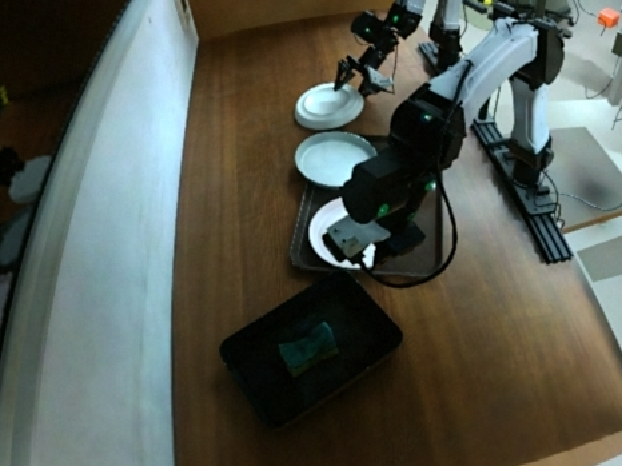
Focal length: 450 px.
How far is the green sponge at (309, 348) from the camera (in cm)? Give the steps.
Actual size ≈ 9.1 cm
Edge pixels: (284, 362), (333, 337)
Size in pixels = √((333 − 284)² + (362 − 337)²) = 55 px
Distance from the camera = focal length × actual size ÷ size in pixels = 450 × 9.1 ÷ 55 = 74.5 cm
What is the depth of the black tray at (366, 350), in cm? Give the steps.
Actual size ≈ 27.2 cm
Edge pixels: (242, 391), (378, 305)
Size in pixels = √((378 − 242)² + (391 − 305)²) = 161 px
Distance from the camera = focal length × actual size ÷ size in pixels = 450 × 27.2 ÷ 161 = 76.0 cm
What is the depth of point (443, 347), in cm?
75.9
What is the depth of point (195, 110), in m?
1.204
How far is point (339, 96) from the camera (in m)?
1.121
